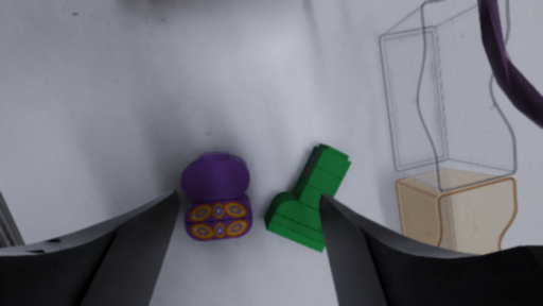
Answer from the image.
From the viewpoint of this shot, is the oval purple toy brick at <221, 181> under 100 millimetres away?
no
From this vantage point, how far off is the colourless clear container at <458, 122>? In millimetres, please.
269 millimetres
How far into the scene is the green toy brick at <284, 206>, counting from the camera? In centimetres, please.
24.3 centimetres
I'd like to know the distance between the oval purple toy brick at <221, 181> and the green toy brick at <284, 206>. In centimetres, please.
6.7 centimetres
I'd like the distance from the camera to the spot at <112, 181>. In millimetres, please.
250 millimetres
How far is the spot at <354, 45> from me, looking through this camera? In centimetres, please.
26.4 centimetres
